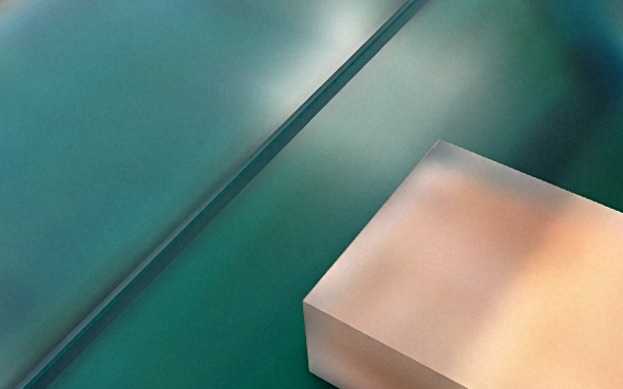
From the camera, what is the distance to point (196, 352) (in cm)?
68.9

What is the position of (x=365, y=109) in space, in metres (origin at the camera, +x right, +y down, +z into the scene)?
(0.053, -0.083, 0.874)

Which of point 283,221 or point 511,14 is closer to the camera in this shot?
point 283,221

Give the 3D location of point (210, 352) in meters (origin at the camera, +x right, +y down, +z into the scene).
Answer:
(-0.078, 0.122, 0.688)

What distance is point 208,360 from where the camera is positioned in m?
0.684

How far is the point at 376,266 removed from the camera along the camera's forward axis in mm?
624

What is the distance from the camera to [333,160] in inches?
32.55

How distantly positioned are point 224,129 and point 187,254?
0.152 meters

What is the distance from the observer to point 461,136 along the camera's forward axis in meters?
0.840

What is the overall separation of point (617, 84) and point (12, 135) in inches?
23.21

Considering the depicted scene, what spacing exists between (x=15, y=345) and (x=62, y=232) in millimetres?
118

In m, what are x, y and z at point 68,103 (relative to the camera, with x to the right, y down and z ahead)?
(-0.243, -0.091, 0.894)

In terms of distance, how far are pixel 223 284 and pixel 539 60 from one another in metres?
0.407

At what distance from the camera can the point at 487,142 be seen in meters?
0.833

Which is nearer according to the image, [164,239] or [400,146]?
[164,239]

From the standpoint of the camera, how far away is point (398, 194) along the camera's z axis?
0.670 m

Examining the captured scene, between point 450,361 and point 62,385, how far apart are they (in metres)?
0.299

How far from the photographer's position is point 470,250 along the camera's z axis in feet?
2.061

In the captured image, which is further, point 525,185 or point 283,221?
point 283,221

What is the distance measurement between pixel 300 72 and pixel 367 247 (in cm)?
32.2

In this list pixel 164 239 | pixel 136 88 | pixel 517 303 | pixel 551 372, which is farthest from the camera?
pixel 136 88

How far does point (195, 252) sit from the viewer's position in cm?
75.9

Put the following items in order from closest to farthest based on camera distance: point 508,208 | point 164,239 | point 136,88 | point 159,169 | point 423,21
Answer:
point 508,208 < point 164,239 < point 159,169 < point 136,88 < point 423,21
